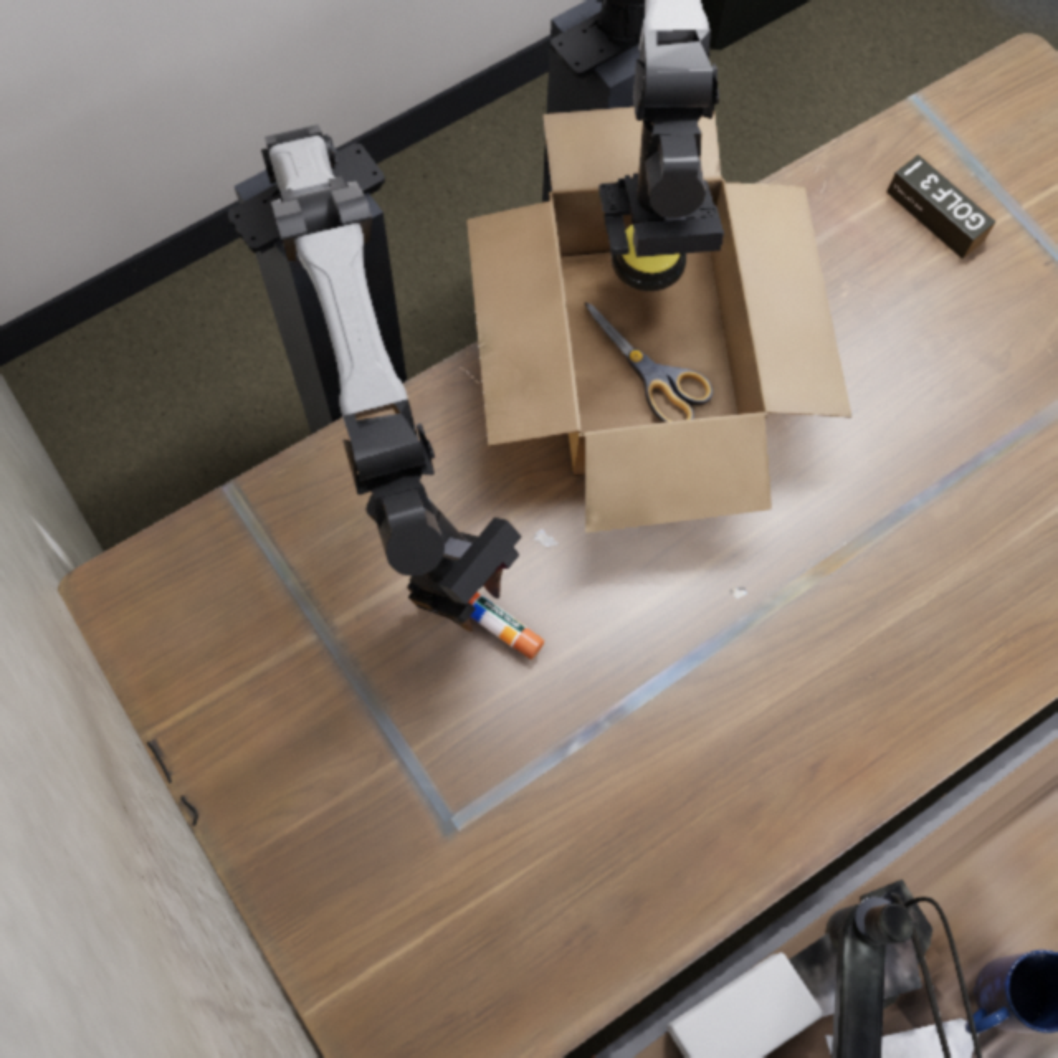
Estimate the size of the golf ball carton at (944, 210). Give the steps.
Actual size ≈ 13.9 cm
Endpoints: (899, 170), (981, 242)
Size in pixels = √((981 − 899)² + (242 − 170)²) = 109 px
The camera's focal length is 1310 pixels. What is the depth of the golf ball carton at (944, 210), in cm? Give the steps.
Depth = focal length × actual size ÷ size in pixels = 1310 × 13.9 ÷ 109 = 167.1 cm
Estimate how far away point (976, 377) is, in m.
1.615
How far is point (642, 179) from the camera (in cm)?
140.9
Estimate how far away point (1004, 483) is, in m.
1.564
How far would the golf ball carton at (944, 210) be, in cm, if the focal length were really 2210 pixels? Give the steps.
Depth = focal length × actual size ÷ size in pixels = 2210 × 13.9 ÷ 109 = 281.8 cm
